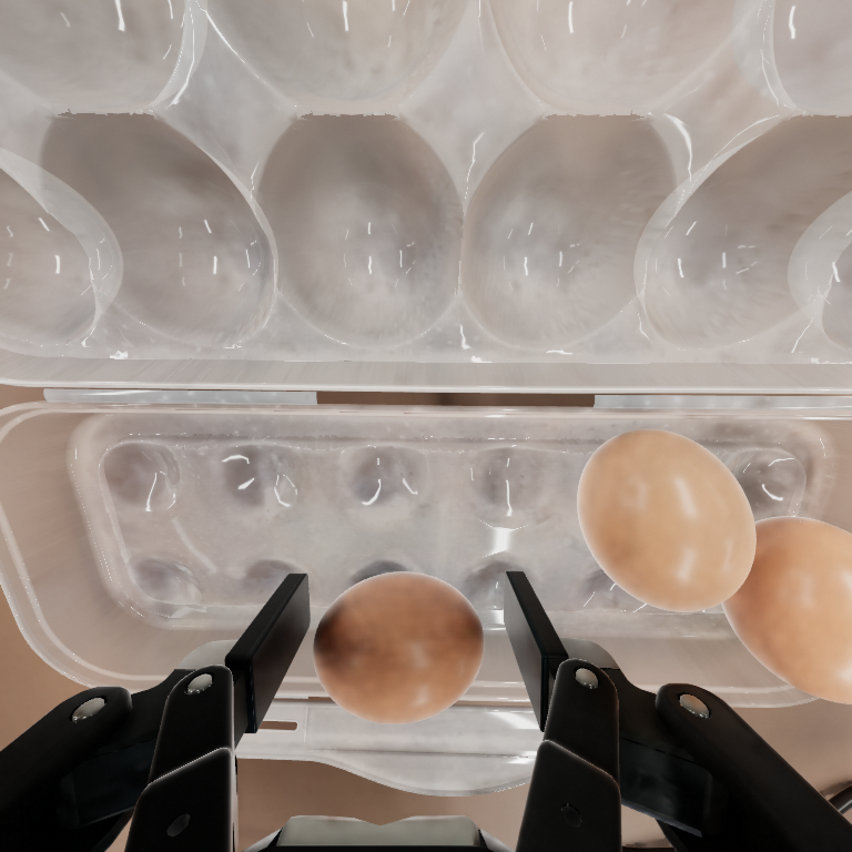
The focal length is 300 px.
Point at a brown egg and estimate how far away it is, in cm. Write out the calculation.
Pixel: (425, 622)
Opposite edges: (312, 647), (484, 647)
Size in pixels = 484 − 312 = 172 px
Real size ≈ 5.6 cm
Distance = focal length × real size ÷ size in pixels = 300 × 5.6 ÷ 172 = 9.8 cm
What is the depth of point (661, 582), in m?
0.081
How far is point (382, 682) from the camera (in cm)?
8.7
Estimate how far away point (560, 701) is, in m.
0.062
